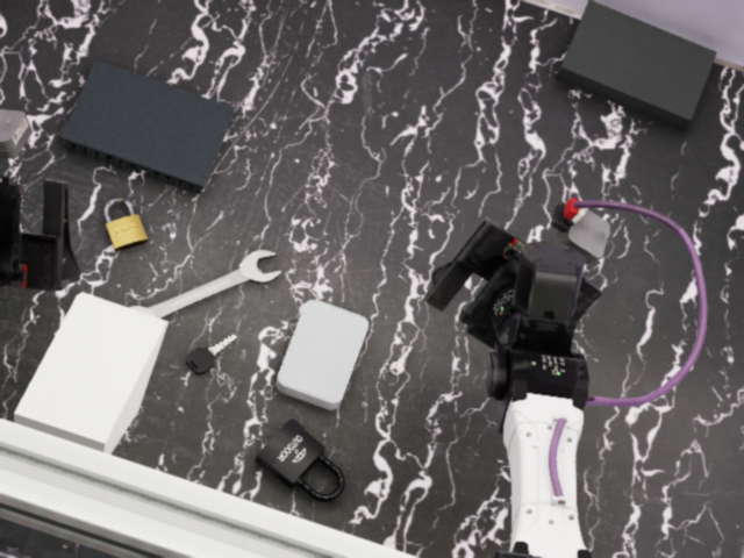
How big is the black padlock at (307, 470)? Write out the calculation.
True span ≈ 8.9 cm
Opposite edges: (272, 437), (336, 498)
Span in pixels = √((336 − 272)² + (498 − 437)²) = 88 px
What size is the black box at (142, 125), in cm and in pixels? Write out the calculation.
True span ≈ 16.0 cm
Opposite edges: (76, 102), (218, 151)
Span in pixels = √((218 − 76)² + (151 − 102)²) = 150 px
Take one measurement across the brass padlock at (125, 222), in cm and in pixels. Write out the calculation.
True span ≈ 3.6 cm
Opposite edges: (107, 229), (139, 217)
Span in pixels = √((139 − 107)² + (229 − 217)²) = 34 px
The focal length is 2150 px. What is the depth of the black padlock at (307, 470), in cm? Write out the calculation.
Depth = focal length × true span / span in pixels = 2150 × 8.9 / 88 = 217.4 cm
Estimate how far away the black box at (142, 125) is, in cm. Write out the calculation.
Depth = focal length × true span / span in pixels = 2150 × 16.0 / 150 = 229.3 cm
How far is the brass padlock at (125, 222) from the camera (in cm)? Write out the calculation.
Depth = focal length × true span / span in pixels = 2150 × 3.6 / 34 = 227.6 cm
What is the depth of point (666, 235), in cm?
235.8
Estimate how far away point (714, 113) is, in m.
2.434
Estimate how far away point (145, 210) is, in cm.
228.4
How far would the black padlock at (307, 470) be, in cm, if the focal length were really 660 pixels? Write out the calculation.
Depth = focal length × true span / span in pixels = 660 × 8.9 / 88 = 66.8 cm
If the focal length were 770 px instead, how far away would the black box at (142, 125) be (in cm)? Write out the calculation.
Depth = focal length × true span / span in pixels = 770 × 16.0 / 150 = 82.1 cm
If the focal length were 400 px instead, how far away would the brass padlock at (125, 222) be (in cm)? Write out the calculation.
Depth = focal length × true span / span in pixels = 400 × 3.6 / 34 = 42.4 cm
